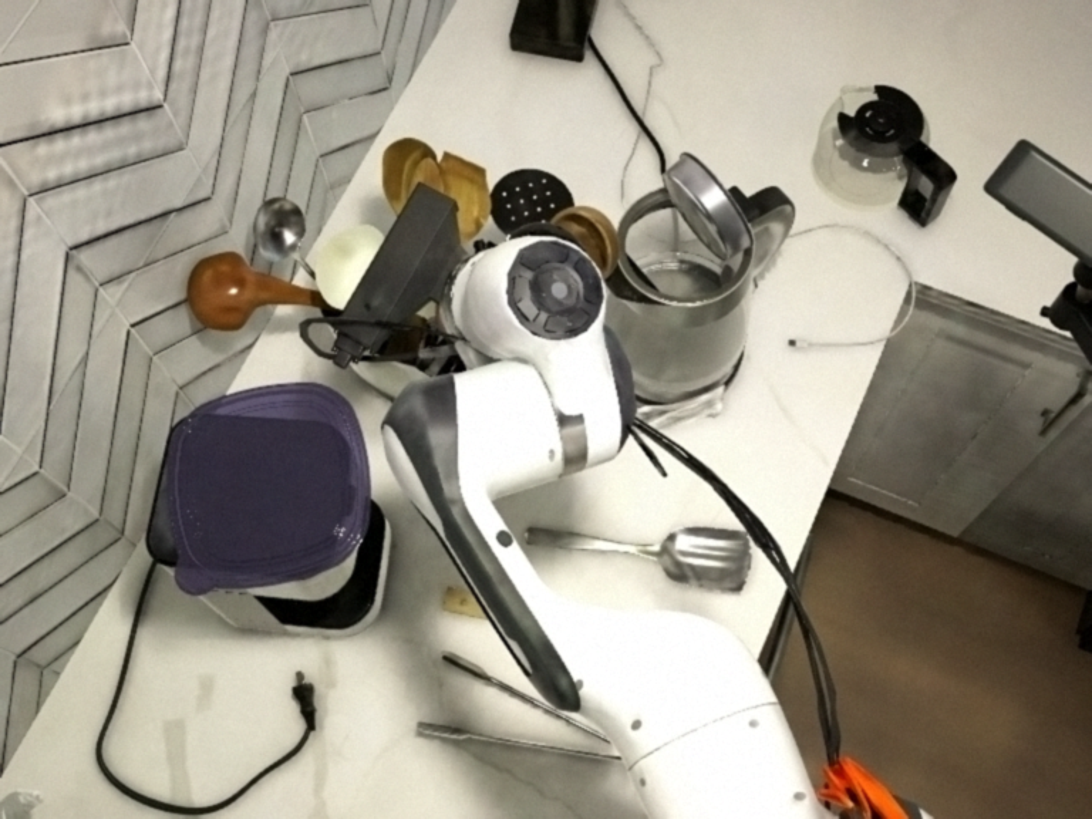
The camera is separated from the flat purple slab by 3.6 feet.
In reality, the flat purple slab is 0.6 feet wide.
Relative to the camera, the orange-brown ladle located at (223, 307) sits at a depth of 4.0 feet.
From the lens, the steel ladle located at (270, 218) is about 4.1 feet away.
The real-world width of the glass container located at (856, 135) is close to 0.5 feet.
